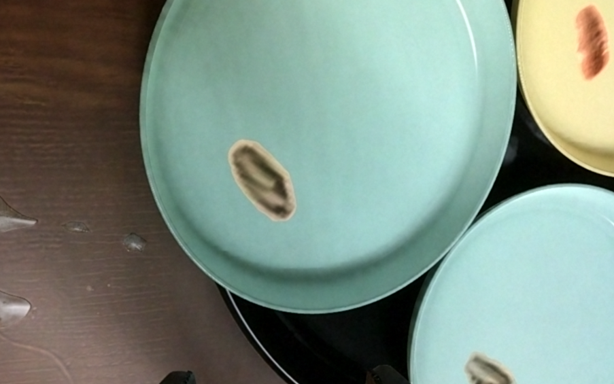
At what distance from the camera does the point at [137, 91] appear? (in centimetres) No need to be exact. 24 cm
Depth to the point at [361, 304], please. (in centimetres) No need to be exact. 26 cm
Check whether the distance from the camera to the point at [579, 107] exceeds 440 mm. nope
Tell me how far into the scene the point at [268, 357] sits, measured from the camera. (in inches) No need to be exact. 10 in
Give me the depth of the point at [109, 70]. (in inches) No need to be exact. 9 in
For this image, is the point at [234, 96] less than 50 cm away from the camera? yep
